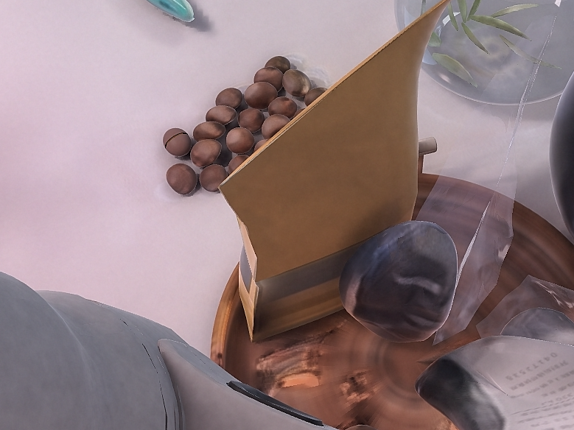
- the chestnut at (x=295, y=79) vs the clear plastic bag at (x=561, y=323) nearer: the clear plastic bag
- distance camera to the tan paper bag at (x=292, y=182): 43cm
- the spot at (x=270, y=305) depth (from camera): 54cm
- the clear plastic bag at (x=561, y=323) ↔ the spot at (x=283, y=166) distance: 21cm
